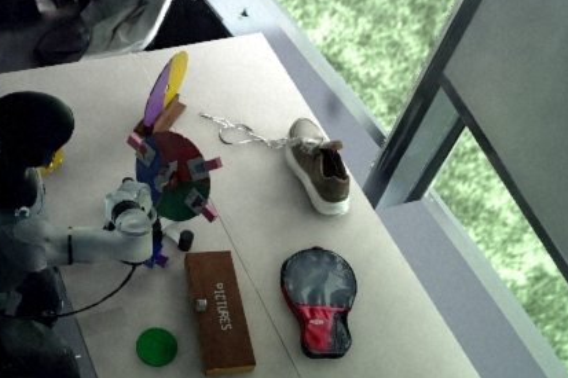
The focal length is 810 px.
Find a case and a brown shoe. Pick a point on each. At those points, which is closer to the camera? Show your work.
Case: at (215, 333), depth ~ 168.5 cm
Brown shoe: at (312, 161), depth ~ 198.8 cm
Compare the depths: 168.5 < 198.8
Closer to the camera: case
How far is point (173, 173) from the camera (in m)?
1.769
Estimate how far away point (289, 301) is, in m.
1.792
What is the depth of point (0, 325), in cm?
174.1
